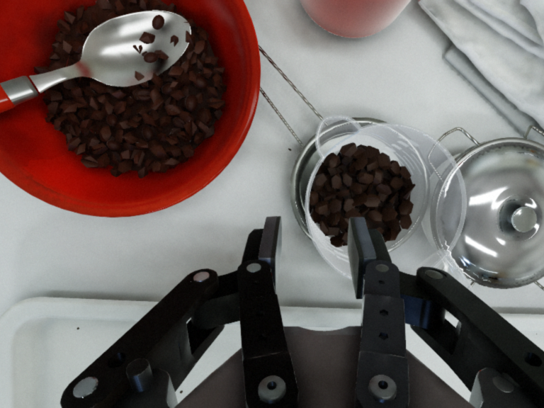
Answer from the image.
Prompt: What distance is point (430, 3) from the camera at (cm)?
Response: Around 24.1 centimeters.

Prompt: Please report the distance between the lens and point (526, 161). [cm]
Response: About 21.9 centimeters.

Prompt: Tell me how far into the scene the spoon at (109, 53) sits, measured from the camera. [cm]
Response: It's 24.0 centimeters away.

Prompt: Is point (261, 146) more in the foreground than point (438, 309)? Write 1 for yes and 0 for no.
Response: 0

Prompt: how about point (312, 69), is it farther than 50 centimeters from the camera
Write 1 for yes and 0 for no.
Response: 0

